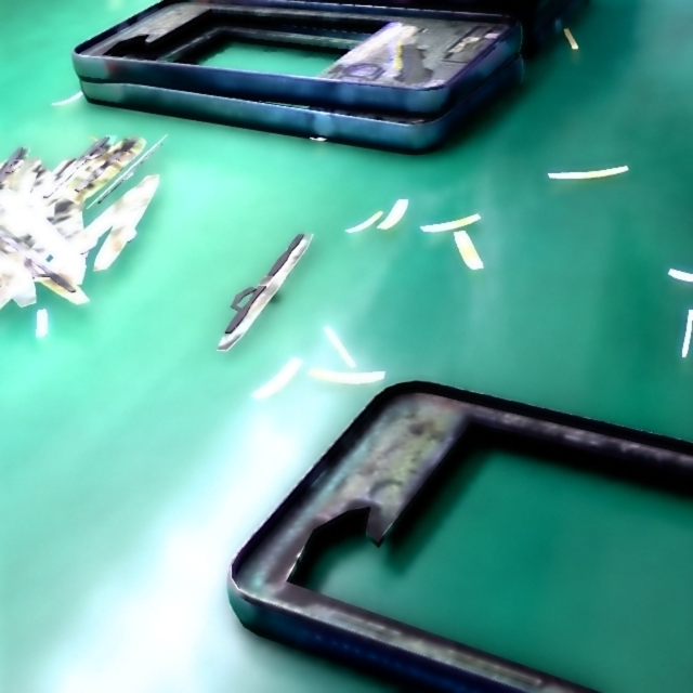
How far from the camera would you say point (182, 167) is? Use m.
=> 0.447
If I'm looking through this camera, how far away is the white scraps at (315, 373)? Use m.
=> 0.323
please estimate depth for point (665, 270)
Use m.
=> 0.352
